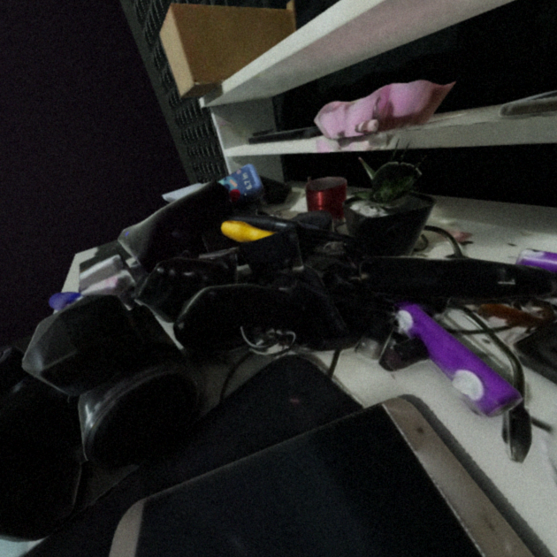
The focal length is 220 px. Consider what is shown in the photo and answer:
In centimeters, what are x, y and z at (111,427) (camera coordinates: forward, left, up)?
(10.0, 7.7, -6.9)

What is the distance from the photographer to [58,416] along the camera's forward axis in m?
0.11

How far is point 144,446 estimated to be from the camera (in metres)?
0.12

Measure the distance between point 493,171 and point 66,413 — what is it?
1.661 ft

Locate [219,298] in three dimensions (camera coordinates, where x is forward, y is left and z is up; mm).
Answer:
(166, 45, -15)

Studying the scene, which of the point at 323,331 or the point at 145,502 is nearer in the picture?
the point at 145,502

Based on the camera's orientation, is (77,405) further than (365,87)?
No

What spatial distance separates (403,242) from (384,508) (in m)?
0.20

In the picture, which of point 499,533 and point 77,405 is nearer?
point 499,533

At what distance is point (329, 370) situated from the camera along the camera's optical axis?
0.472 ft

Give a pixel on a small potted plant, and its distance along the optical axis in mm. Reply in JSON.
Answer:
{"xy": [395, 219], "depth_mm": 191}

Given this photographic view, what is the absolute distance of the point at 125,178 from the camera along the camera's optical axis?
1.48m

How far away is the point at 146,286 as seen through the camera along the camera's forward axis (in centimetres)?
19.8

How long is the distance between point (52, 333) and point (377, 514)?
163 millimetres

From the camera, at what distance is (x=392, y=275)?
0.16 m

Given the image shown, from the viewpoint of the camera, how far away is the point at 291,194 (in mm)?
511

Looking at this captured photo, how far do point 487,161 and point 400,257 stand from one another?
28.0cm

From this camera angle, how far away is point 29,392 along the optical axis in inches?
4.11
